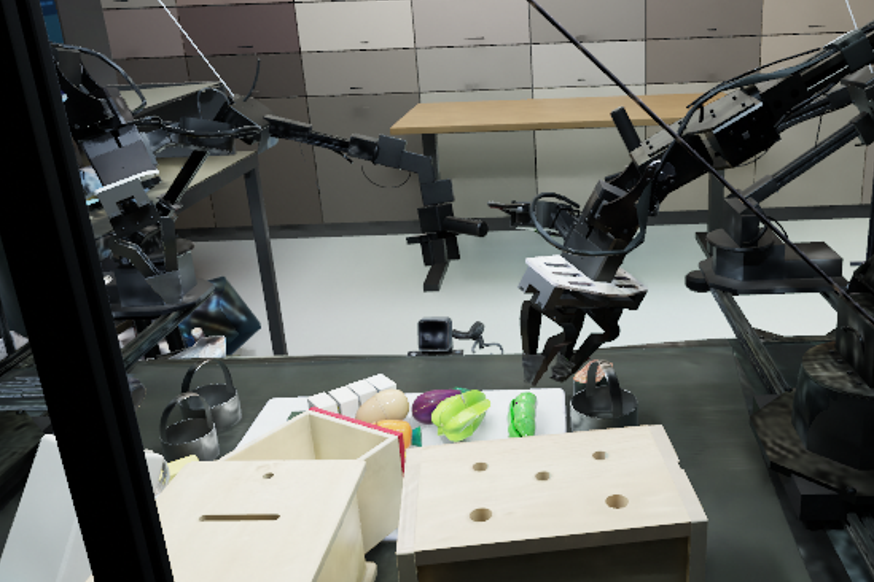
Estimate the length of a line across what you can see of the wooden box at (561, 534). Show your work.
Actual span ~ 20.7 cm
Edges: (397, 534), (706, 534)
Span in the image = 706 - 397 = 309 px
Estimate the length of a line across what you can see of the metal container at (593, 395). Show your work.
Actual span ~ 6.6 cm
Edges: (573, 397), (630, 392)
Span in the image = sqrt((630 - 573)**2 + (397 - 392)**2) = 57 px
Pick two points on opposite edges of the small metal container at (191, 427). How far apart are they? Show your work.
Actual span ~ 5.9 cm
Edges: (159, 430), (214, 425)
Span in the image = sqrt((214 - 159)**2 + (430 - 425)**2) = 55 px
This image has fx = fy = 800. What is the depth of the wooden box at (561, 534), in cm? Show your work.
Depth = focal length * actual span / span in the image = 800 * 20.7 / 309 = 53.6 cm
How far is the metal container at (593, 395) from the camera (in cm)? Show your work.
Depth = focal length * actual span / span in the image = 800 * 6.6 / 57 = 92.6 cm
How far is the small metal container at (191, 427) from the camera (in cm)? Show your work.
Depth = focal length * actual span / span in the image = 800 * 5.9 / 55 = 85.8 cm
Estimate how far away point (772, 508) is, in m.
0.752
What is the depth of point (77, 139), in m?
0.703
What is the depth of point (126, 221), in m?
0.681
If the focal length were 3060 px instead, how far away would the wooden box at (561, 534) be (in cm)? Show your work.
Depth = focal length * actual span / span in the image = 3060 * 20.7 / 309 = 205.0 cm
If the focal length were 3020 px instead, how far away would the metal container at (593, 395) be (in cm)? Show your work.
Depth = focal length * actual span / span in the image = 3020 * 6.6 / 57 = 349.7 cm
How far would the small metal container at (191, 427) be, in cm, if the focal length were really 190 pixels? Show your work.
Depth = focal length * actual span / span in the image = 190 * 5.9 / 55 = 20.4 cm
